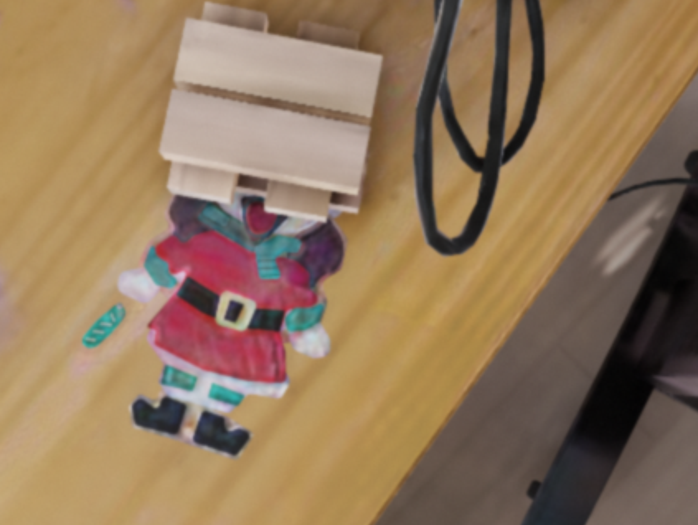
The wooden block at (231,136) appears at a camera distance of 387 millimeters.
Taking depth into account, the point at (258,349) and the wooden block at (231,136) are 90 millimeters apart.
In the real scene, the point at (121,146) and the point at (10,430) are separated by 121 millimeters, point to point.
The Euclidean distance from the point at (246,492) to the point at (33,108) measures 178 millimeters.
From where the picture was taken, the point at (121,146) is about 430 millimeters away.
From the point at (108,459) to the point at (357,177) it is 150 millimeters.
